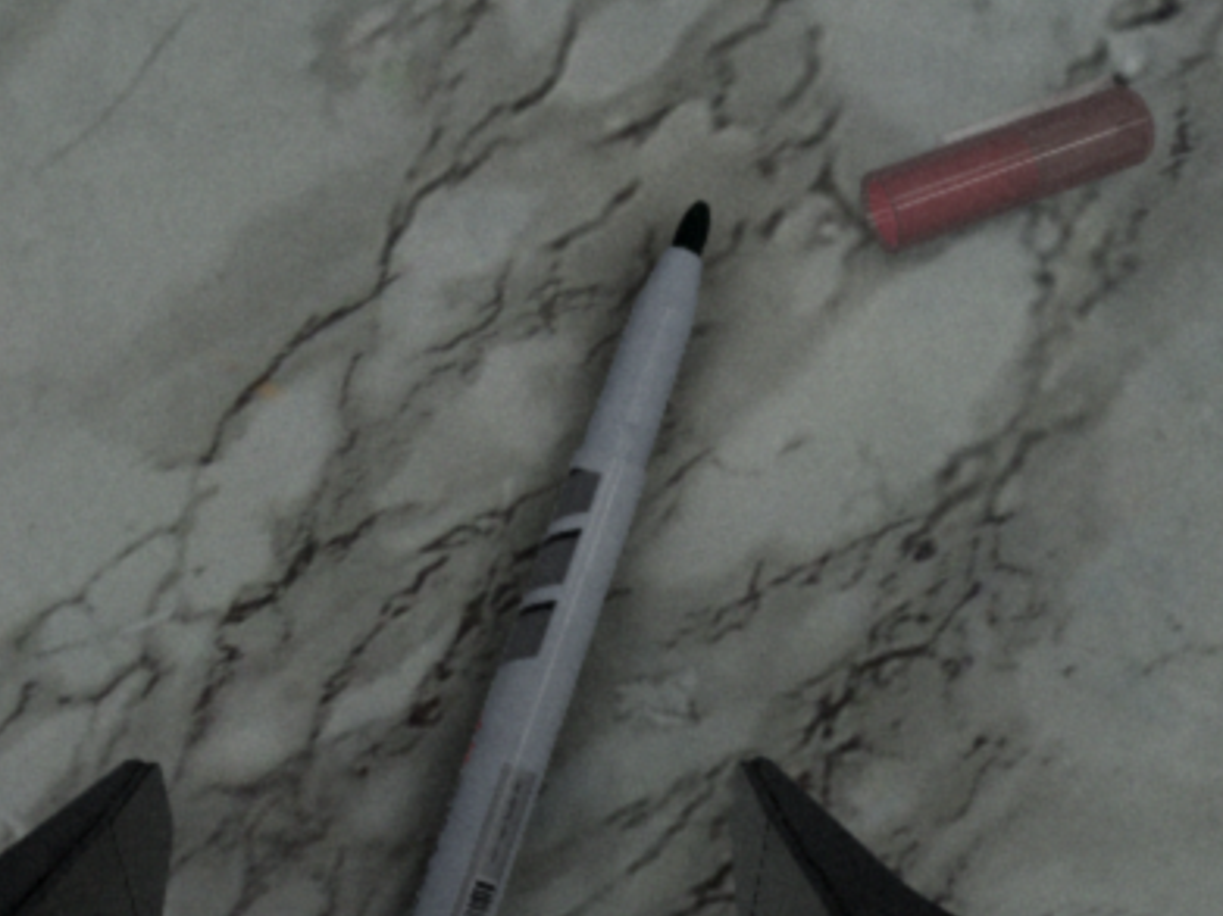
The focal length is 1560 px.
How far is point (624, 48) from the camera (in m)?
0.232
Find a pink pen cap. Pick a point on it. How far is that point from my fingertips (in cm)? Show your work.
Where the fingertips would meet: at (449, 739), depth ≈ 14.2 cm
Pink pen cap: at (933, 207), depth ≈ 21.7 cm
Forward = object depth - fingertip depth = 21.7 - 14.2 = 7.5 cm
Right of the fingertips ≈ 6.1 cm
Down from the fingertips ≈ -5.9 cm
Total distance = sqrt(forward^2 + right^2 + down^2) = sqrt(7.5^2 + 6.1^2 + (-5.9)^2) = 11.3 cm
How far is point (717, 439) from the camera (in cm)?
22.1
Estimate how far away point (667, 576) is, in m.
0.216
